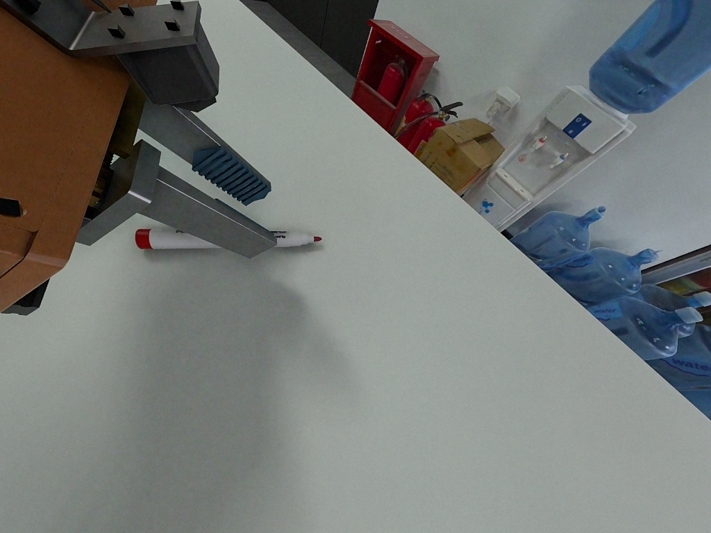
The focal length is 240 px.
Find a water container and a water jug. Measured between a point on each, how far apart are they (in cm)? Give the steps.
Water container: pixel (670, 35), depth ~ 70.0 cm
Water jug: pixel (557, 227), depth ~ 119.0 cm
Difference in the image plane ~ 49.0 cm
Depth difference = 119.0 - 70.0 = 49.0 cm
Distance = sqrt(difference in the image plane**2 + depth difference**2) = sqrt(49.0**2 + 49.0**2) = 69.3 cm
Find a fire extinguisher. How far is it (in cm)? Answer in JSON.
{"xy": [394, 77], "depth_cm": 136.3}
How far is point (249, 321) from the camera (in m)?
0.157
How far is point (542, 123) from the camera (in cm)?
100.4
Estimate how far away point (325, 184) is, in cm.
24.6
